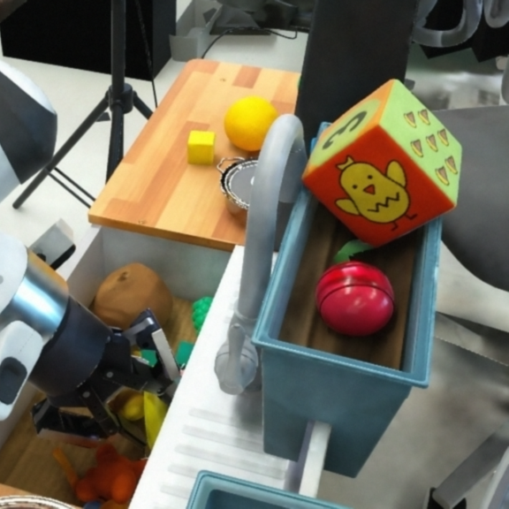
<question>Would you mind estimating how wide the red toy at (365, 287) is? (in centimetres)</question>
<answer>4.9 cm.</answer>
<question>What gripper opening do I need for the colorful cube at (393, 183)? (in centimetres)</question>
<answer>10.2 cm.</answer>
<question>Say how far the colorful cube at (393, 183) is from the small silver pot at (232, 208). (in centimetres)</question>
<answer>28.9 cm.</answer>
